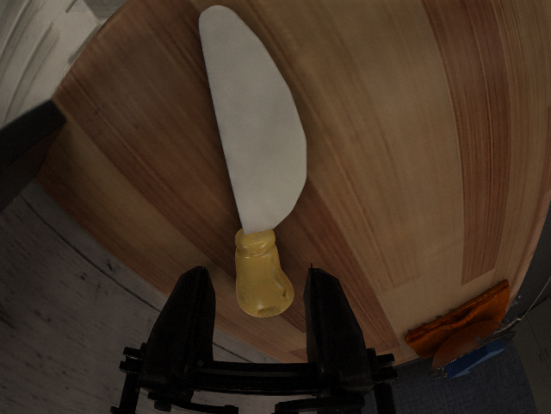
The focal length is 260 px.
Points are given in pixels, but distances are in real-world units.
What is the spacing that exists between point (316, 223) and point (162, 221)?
6.5 centimetres

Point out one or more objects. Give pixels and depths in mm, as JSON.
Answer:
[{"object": "orange cloth", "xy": [424, 339], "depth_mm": 174}, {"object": "silver metal bowl", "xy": [482, 337], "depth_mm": 144}, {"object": "toy knife", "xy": [277, 171], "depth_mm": 81}]

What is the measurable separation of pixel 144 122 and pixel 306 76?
0.179ft

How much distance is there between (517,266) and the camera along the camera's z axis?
0.138 metres

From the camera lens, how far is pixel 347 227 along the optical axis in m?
0.105

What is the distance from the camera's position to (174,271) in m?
0.124

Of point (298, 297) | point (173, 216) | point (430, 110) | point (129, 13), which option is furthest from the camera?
point (298, 297)

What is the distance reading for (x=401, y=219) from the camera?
0.103 metres

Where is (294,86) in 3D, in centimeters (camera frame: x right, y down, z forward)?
(0.5, -3.6, 7.0)

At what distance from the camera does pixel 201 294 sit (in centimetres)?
9.0

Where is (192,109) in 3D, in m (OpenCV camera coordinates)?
(-0.026, -0.030, 0.074)

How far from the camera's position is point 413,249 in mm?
116

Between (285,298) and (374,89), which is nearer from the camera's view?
(374,89)

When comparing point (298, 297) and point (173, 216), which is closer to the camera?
point (173, 216)

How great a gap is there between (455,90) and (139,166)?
0.117m

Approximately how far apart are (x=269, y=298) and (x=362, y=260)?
4.9cm

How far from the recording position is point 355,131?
79mm

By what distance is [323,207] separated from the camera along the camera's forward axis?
9.9 cm
